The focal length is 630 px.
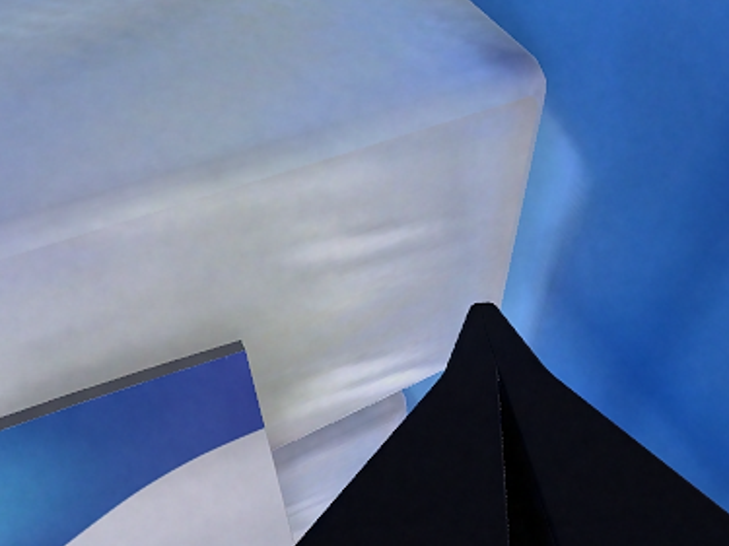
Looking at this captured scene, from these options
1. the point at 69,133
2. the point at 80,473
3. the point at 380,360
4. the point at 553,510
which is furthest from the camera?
the point at 380,360

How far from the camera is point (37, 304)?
89mm

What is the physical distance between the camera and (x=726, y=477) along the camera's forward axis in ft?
0.310

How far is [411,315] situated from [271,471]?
1.74 inches

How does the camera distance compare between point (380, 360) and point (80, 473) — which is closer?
point (80, 473)

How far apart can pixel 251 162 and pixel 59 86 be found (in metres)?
0.031

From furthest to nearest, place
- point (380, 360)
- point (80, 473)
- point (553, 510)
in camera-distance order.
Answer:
point (380, 360), point (80, 473), point (553, 510)

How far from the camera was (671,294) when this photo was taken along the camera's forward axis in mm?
92

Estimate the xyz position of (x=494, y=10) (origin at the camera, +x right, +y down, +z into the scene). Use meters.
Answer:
(0.023, -0.047, 0.110)

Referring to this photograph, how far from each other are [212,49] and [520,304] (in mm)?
82

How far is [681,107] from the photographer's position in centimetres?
7.8

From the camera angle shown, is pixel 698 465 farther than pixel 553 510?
Yes

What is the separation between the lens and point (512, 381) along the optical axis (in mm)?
85

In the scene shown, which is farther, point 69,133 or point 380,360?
point 380,360

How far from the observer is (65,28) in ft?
0.350

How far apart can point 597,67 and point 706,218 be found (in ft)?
0.091

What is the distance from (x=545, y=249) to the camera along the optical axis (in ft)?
0.402

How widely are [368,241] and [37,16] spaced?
64mm

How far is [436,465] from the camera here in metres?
0.066

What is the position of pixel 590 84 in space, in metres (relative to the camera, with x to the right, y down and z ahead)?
(0.034, -0.029, 0.093)

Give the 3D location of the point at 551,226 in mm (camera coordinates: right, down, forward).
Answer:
(36, -9, 117)

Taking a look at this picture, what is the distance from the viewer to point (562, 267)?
0.389 feet
